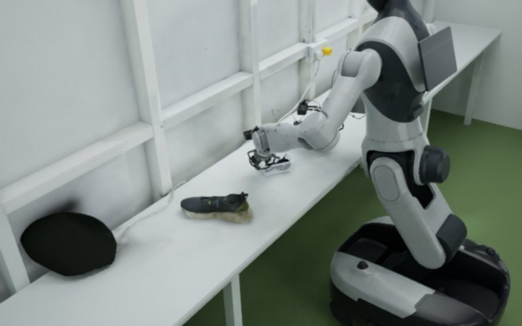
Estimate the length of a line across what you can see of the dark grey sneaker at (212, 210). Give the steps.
Physical size ≈ 24.9 cm
Edge pixels: (185, 213), (249, 207)
Apparent size = √((249 − 185)² + (213 − 207)²) = 64 px
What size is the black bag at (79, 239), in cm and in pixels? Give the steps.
Physical size ≈ 27.0 cm
Edge pixels: (29, 257), (109, 229)
Apparent size = √((109 − 29)² + (257 − 229)²) = 85 px
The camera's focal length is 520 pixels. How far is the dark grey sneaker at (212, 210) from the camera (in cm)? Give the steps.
Depth = focal length × physical size / apparent size = 520 × 24.9 / 64 = 202.3 cm
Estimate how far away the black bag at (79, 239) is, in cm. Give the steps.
Depth = focal length × physical size / apparent size = 520 × 27.0 / 85 = 165.2 cm
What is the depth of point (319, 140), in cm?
164.8
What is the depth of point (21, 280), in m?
1.646
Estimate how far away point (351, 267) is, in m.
2.238
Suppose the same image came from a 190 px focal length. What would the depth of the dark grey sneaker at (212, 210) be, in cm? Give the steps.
Depth = focal length × physical size / apparent size = 190 × 24.9 / 64 = 73.9 cm
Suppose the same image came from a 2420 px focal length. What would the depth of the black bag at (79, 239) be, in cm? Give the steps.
Depth = focal length × physical size / apparent size = 2420 × 27.0 / 85 = 768.7 cm
